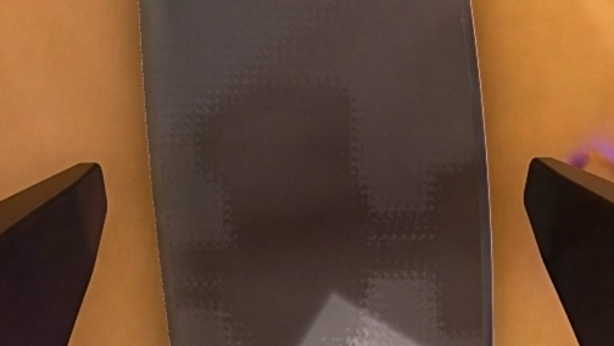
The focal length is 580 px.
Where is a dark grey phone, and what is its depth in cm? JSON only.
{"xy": [322, 247], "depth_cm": 12.5}
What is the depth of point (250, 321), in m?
0.12
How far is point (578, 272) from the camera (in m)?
0.09
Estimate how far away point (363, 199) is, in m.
0.12
